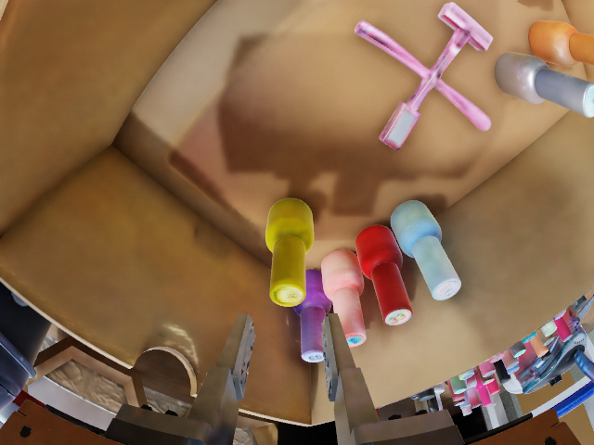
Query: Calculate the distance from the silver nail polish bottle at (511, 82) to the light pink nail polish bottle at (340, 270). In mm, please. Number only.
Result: 175
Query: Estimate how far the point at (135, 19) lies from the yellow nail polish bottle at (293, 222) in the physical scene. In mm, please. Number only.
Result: 135
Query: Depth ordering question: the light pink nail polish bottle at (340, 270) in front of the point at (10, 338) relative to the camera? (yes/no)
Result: No
